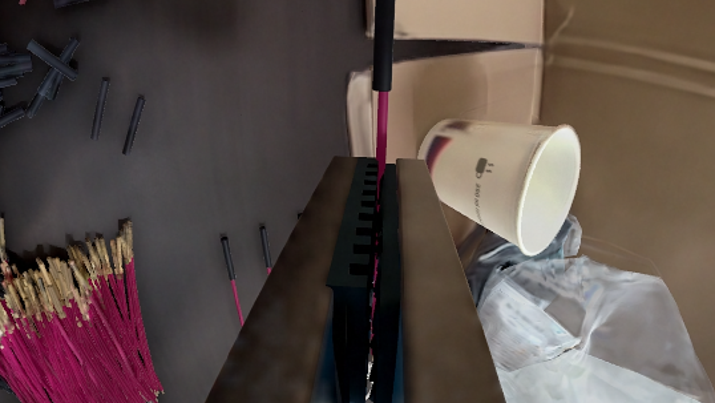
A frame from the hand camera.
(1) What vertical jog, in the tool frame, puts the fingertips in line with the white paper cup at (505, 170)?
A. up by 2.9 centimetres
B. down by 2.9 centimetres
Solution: B
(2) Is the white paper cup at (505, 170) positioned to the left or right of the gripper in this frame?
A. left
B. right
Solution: B
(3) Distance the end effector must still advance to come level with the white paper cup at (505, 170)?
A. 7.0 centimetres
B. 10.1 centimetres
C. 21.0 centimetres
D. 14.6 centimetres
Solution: B
